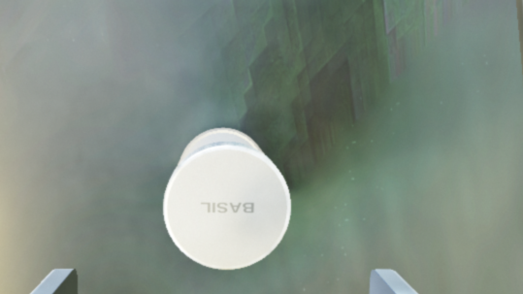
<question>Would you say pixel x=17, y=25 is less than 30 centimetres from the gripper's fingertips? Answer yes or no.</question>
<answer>Yes</answer>
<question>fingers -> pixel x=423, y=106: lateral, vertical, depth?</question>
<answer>Right: 10.1 centimetres; up: 5.3 centimetres; forward: 12.1 centimetres</answer>
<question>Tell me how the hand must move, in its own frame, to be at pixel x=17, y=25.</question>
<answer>Left: 9.9 centimetres; up: 9.2 centimetres; forward: 11.6 centimetres</answer>
